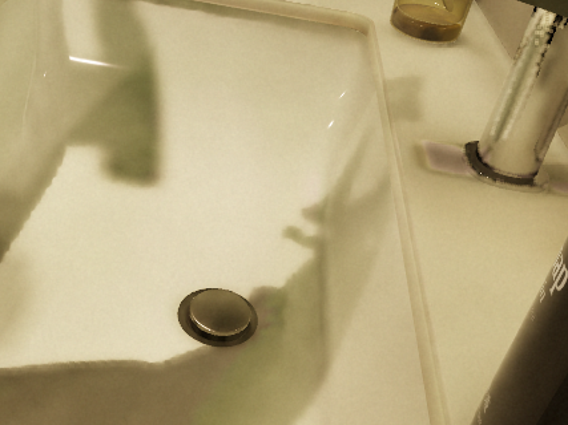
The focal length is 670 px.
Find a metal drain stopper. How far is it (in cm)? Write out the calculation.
Pixel: (222, 310)
Edges: (178, 317), (257, 317)
Span in the image = 257 - 178 = 79 px
True span ≈ 6.3 cm
Depth = focal length * true span / span in the image = 670 * 6.3 / 79 = 53.4 cm
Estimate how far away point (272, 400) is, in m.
0.440
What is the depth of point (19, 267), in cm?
51.0
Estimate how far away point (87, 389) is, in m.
0.428
